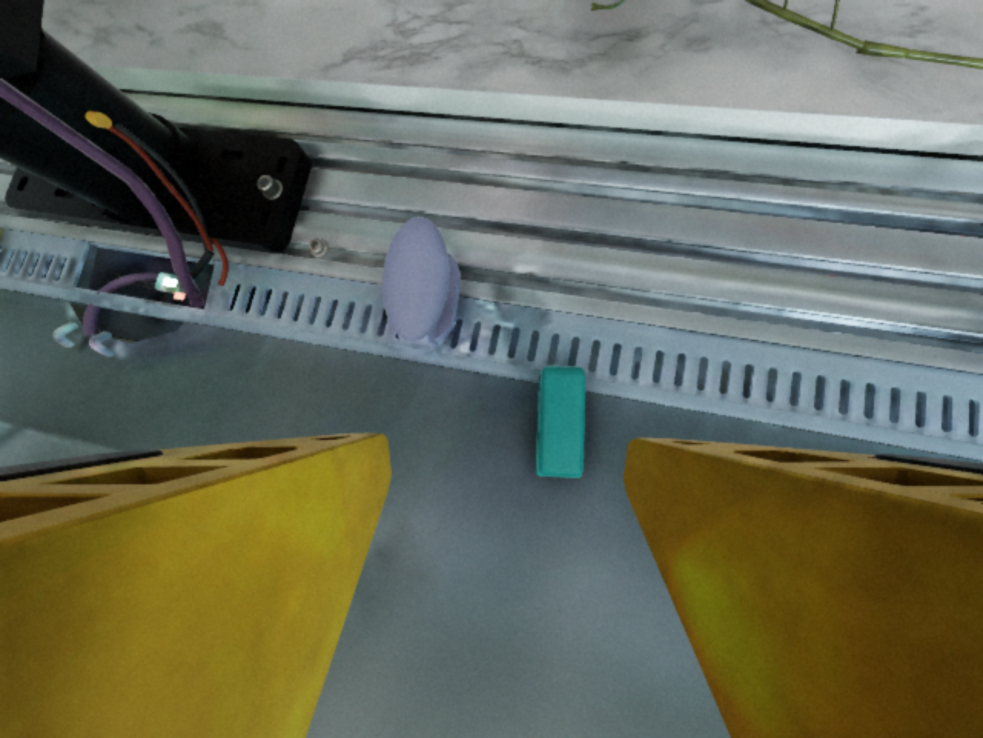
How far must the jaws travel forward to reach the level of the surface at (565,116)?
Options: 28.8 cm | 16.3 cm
16.3 cm
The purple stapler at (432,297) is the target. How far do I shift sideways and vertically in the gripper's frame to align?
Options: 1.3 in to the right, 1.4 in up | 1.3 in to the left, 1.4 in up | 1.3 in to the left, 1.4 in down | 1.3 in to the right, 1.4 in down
1.3 in to the left, 1.4 in up
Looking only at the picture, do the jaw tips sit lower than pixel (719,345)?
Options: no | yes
yes
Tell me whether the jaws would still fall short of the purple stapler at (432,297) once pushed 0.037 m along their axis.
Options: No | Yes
Yes
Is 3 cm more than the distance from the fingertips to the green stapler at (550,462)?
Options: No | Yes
No
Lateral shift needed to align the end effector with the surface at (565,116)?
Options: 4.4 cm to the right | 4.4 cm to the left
4.4 cm to the right
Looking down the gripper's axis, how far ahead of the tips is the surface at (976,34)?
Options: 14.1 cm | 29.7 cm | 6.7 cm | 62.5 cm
14.1 cm
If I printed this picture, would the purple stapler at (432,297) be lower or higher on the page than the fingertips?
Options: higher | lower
higher
